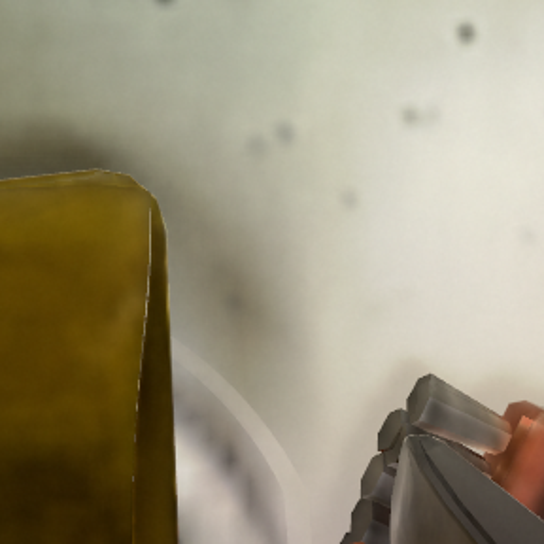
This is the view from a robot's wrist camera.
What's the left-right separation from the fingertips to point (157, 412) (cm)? The side offset from the fingertips to point (157, 412) works out to 0.4 cm right.
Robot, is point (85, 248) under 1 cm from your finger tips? no
